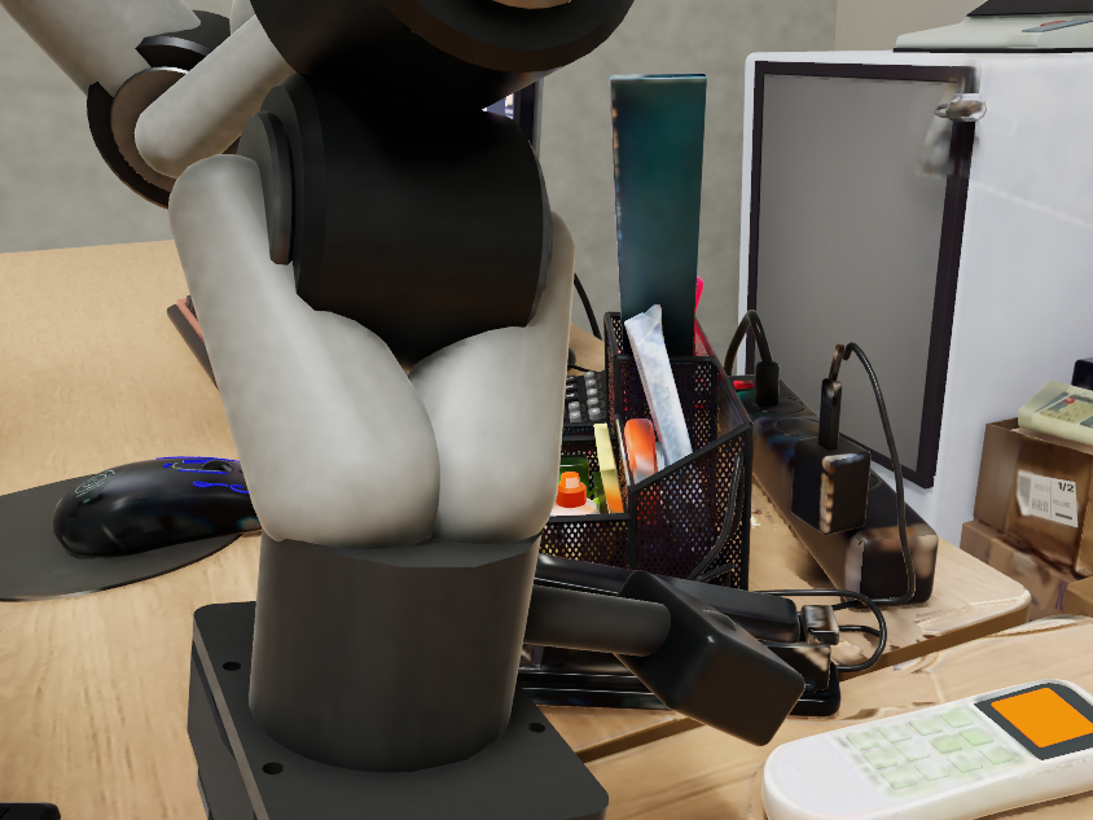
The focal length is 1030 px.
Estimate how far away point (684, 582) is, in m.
0.449
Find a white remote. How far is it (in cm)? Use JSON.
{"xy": [828, 784], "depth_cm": 37.4}
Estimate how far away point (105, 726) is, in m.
0.444
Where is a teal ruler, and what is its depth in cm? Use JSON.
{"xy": [637, 106], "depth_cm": 42.1}
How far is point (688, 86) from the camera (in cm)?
41.4
